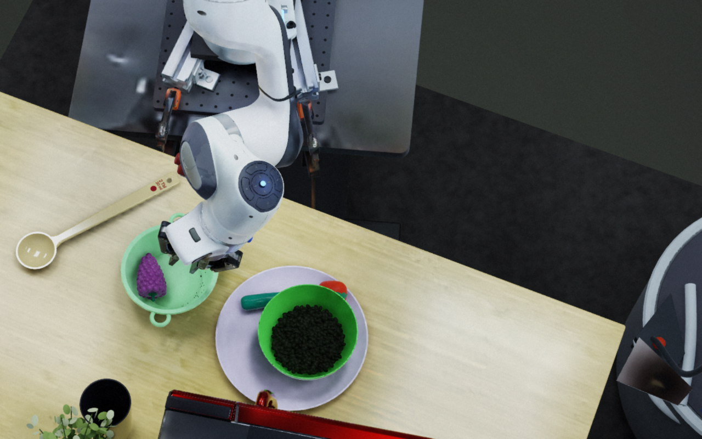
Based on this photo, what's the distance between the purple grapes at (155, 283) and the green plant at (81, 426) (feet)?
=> 1.0
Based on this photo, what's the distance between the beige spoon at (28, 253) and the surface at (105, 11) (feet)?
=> 1.6
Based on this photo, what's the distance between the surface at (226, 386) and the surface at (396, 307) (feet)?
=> 1.0
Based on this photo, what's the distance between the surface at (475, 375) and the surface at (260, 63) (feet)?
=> 2.1
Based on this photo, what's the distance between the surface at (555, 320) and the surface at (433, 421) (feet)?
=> 0.9
